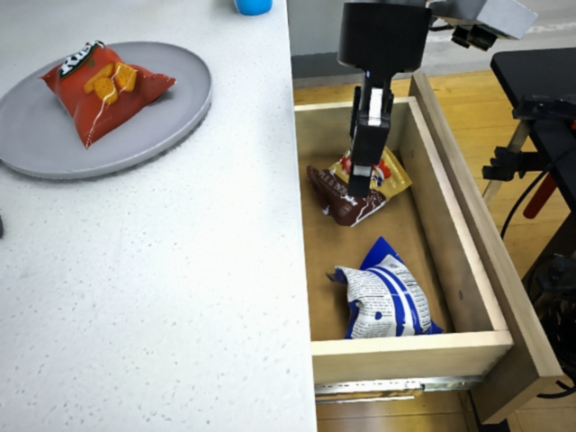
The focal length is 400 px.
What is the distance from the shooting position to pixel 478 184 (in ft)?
4.964

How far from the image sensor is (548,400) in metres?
1.027

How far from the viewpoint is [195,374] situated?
0.920 feet

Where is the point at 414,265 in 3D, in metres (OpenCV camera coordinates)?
(0.157, 0.062, 0.499)

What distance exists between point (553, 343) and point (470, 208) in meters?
0.274

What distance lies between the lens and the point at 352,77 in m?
2.030

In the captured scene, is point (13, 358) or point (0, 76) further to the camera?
point (0, 76)

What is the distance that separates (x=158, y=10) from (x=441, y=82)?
1627mm

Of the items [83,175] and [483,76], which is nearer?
[83,175]

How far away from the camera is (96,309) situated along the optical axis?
319 millimetres

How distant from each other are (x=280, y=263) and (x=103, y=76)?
11.91 inches

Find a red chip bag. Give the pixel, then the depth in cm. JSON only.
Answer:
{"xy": [128, 89], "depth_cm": 45.7}

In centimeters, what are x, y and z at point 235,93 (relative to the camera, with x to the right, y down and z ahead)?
(-6.6, -15.3, 49.9)

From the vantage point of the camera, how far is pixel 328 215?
561 millimetres

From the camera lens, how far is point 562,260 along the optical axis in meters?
0.431

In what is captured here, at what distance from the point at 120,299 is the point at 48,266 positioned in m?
0.081

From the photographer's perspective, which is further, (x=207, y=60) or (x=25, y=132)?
(x=207, y=60)

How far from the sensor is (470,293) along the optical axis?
39.6 cm
